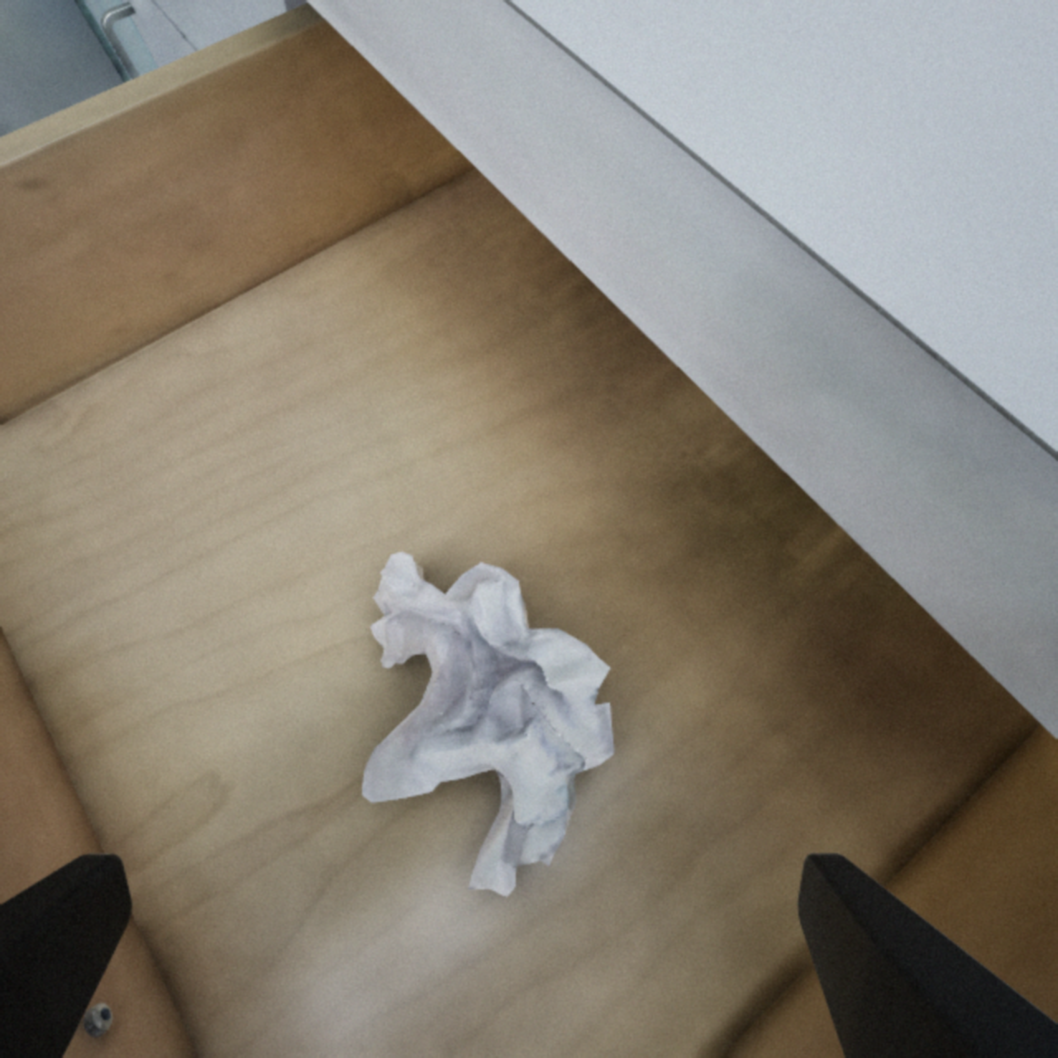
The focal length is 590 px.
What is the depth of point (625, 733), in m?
0.20
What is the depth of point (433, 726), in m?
0.18
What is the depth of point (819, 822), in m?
0.19
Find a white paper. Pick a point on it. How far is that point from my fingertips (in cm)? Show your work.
Where the fingertips would meet: pixel (464, 884), depth ≈ 7.6 cm
White paper: pixel (524, 693), depth ≈ 16.9 cm
Ahead = object depth − fingertip depth = 16.9 − 7.6 = 9.3 cm
Right of the fingertips ≈ 0.7 cm
Down from the fingertips ≈ 0.1 cm
Total distance = √(ahead² + right² + down²) = √(9.3² + 0.7² + 0.1²) = 9.3 cm
